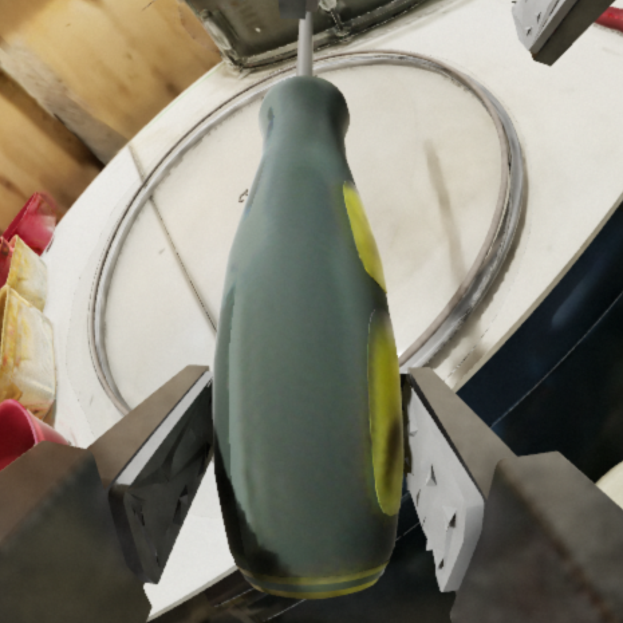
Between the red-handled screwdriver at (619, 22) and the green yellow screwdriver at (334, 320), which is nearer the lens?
green yellow screwdriver
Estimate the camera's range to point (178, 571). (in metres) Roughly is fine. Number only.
0.19
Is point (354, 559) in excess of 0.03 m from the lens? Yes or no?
Yes
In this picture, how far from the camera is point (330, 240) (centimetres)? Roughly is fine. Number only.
6
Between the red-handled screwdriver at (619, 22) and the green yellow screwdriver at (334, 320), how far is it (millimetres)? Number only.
417
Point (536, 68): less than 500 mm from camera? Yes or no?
Yes
